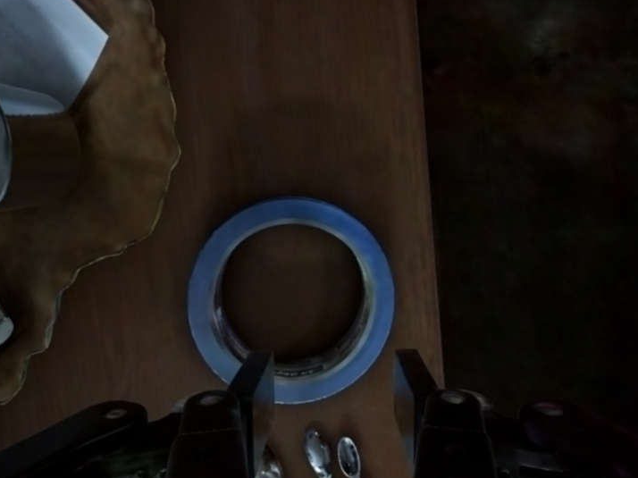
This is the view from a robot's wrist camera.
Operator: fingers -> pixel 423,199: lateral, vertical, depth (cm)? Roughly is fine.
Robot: 5 cm right, 6 cm up and 9 cm forward to reach pixel 423,199.
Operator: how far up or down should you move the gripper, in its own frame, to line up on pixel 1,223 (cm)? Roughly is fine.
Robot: Target offset 5 cm up.
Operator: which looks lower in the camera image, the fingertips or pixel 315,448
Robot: In the camera image, pixel 315,448 appears lower than the fingertips.
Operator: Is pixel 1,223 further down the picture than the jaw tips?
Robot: No.
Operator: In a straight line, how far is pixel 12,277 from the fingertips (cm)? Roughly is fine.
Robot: About 15 cm.
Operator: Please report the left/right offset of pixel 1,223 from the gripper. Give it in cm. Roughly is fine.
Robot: Maybe 15 cm left.
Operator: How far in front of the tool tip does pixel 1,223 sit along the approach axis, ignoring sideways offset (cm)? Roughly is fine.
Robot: Approximately 6 cm.
